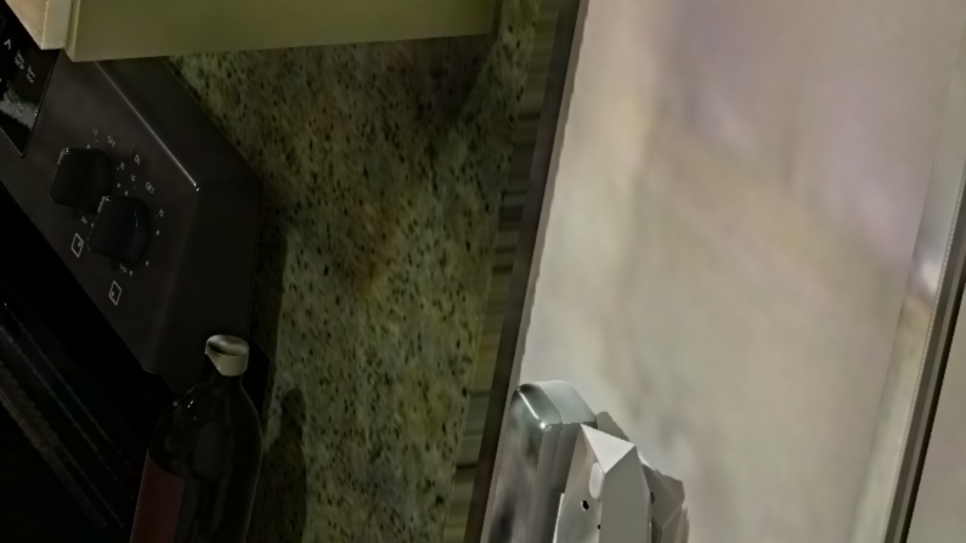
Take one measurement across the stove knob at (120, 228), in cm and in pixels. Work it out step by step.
Real size ≈ 4.8 cm
Endpoints: (110, 258), (132, 196)
Apparent size = √((132 - 110)² + (258 - 196)²) = 66 px
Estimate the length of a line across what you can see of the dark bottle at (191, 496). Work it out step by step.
Real size ≈ 8.3 cm
Endpoints: (140, 486), (251, 509)
Apparent size = √((251 - 140)² + (509 - 486)²) = 113 px
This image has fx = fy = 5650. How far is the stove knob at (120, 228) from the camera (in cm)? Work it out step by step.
Distance = focal length × real size / apparent size = 5650 × 4.8 / 66 = 410.9 cm
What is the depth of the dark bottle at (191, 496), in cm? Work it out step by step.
Distance = focal length × real size / apparent size = 5650 × 8.3 / 113 = 415.0 cm
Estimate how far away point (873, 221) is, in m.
3.45
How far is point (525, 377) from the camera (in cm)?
389.9
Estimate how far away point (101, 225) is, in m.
4.12
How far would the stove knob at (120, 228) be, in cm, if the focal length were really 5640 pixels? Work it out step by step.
Distance = focal length × real size / apparent size = 5640 × 4.8 / 66 = 410.2 cm
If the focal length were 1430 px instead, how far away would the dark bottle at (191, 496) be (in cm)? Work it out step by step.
Distance = focal length × real size / apparent size = 1430 × 8.3 / 113 = 105.0 cm
